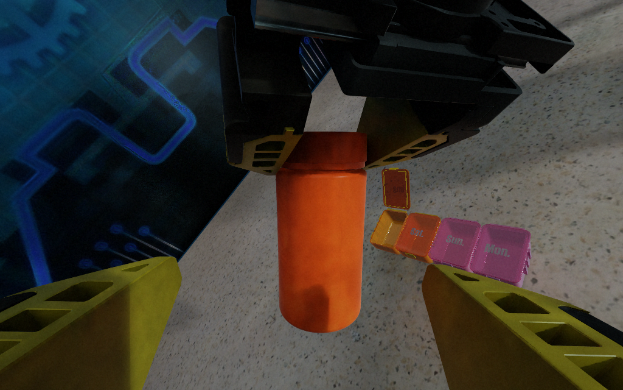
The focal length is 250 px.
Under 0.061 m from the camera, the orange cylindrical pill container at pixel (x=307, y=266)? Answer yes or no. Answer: no
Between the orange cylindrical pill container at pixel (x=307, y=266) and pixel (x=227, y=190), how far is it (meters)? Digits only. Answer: 0.486
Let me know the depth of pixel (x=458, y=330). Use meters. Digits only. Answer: 0.074
